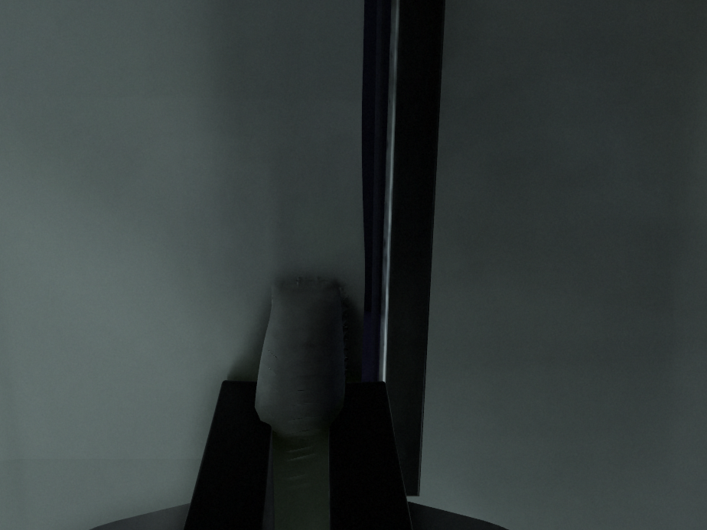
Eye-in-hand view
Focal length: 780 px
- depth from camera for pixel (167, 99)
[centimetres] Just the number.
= 8.5
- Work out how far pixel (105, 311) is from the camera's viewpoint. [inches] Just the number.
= 3.7
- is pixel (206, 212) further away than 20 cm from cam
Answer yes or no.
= No
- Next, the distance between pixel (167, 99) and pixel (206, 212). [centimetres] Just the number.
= 1.3
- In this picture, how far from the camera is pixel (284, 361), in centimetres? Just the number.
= 8.4
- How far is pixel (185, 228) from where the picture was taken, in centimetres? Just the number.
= 9.0
